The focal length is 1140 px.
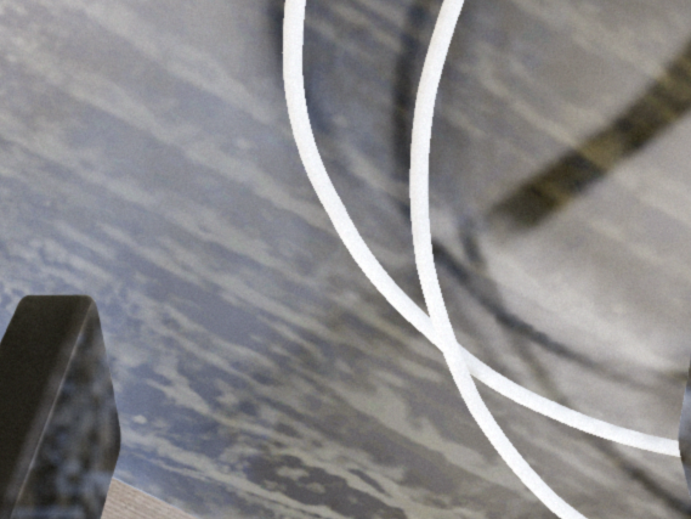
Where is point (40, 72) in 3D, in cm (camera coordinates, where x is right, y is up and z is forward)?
(-4.8, 3.0, 18.3)

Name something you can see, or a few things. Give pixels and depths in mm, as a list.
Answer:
- white charger cable [482, 372]: 195 mm

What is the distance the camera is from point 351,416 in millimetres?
223

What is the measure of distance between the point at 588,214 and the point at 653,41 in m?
0.03

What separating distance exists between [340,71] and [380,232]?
1.24 inches

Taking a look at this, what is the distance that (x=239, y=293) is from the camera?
207 millimetres

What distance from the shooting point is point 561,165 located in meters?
0.19

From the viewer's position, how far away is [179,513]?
134.5cm

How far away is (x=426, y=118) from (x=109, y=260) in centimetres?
6.7

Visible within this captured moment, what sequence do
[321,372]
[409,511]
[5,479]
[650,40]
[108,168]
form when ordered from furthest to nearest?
[409,511], [321,372], [108,168], [650,40], [5,479]

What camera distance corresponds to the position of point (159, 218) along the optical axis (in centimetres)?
19.8

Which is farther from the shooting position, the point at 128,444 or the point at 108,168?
the point at 128,444

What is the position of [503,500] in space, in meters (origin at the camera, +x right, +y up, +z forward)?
(0.032, -0.049, 0.234)

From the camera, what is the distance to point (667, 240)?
19.3 cm

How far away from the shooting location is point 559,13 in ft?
0.56

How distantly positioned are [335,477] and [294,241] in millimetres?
59

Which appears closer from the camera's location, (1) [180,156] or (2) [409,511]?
(1) [180,156]

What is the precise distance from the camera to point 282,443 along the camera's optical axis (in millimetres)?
229
